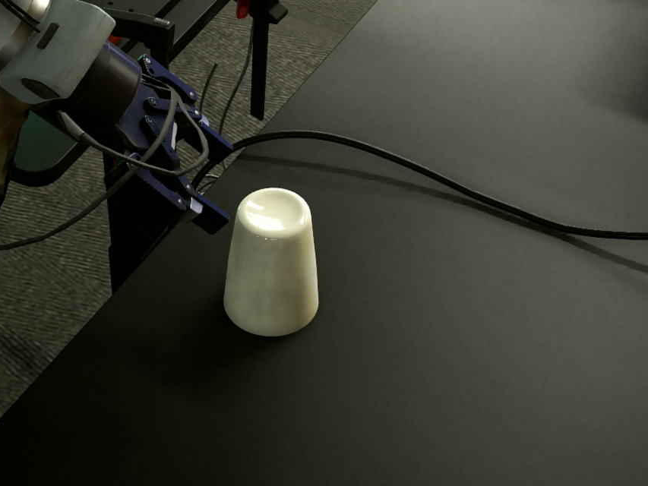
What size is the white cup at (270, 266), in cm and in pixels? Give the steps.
Physical size: about 12.5 cm
Opposite edges: (270, 188), (270, 336)
Size in the image = 336 - 188 = 148 px
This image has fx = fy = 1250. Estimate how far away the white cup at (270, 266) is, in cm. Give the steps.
Distance = focal length * physical size / size in the image = 1250 * 12.5 / 148 = 105.6 cm
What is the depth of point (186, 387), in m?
1.003
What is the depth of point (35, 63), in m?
0.842
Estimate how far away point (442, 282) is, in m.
1.095
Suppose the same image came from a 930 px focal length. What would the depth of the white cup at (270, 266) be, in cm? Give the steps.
Distance = focal length * physical size / size in the image = 930 * 12.5 / 148 = 78.5 cm
